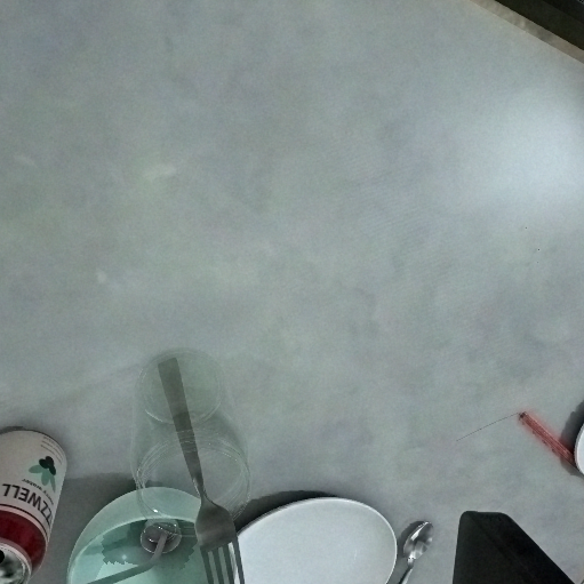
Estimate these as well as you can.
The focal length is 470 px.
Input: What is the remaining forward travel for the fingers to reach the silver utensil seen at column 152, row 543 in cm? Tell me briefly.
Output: Close to 30.5 cm.
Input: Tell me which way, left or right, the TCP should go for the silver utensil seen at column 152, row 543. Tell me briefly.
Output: left
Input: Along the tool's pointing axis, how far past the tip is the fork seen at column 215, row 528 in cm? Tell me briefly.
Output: 16.2 cm more.
